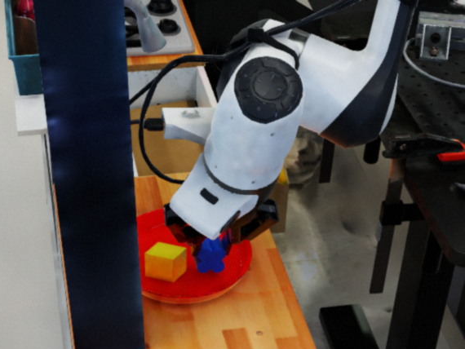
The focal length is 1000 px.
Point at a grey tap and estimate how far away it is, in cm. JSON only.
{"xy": [147, 26], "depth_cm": 149.5}
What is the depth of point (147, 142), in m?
1.71
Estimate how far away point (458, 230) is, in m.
1.18
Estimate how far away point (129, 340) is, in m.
1.18
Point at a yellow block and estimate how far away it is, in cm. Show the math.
Pixel: (161, 258)
Opposite edges: (161, 279), (169, 243)
Size in the image = √((169 - 161)² + (279 - 243)²) = 37 px
Physical size ≈ 4.7 cm
Depth = focal length · physical size / size in the image = 1000 · 4.7 / 37 = 127.0 cm
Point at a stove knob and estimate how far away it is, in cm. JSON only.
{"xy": [169, 23], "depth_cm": 179.3}
